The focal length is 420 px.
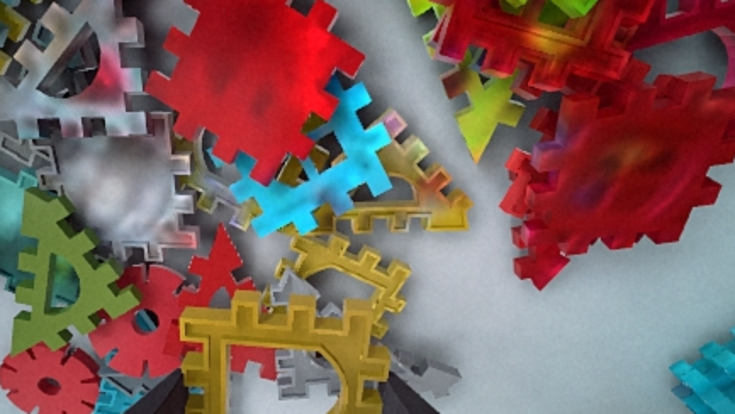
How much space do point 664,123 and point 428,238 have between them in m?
0.07

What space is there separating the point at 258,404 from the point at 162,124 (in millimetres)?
131

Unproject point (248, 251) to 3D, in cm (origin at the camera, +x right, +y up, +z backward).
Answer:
(-4.7, -1.8, -15.6)

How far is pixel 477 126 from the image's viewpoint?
0.14 metres

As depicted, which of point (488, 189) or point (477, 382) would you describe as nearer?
point (488, 189)

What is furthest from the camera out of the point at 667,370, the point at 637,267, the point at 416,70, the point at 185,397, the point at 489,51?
the point at 667,370

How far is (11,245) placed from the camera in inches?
5.35

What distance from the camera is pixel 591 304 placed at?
18.6cm

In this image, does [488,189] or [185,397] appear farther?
[488,189]

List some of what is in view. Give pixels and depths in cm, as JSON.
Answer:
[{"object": "yellow frame tile", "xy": [328, 333], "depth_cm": 9.6}, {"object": "red tile", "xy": [245, 68], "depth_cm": 11.9}]

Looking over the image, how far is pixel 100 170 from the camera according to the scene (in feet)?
0.42

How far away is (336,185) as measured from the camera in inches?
5.28

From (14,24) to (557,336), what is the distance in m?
0.23

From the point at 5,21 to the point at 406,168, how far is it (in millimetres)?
131

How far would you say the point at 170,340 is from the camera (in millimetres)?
140

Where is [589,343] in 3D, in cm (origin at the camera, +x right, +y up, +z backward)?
(9.1, -6.0, -19.3)

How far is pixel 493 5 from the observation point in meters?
0.12

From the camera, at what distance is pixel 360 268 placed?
161mm
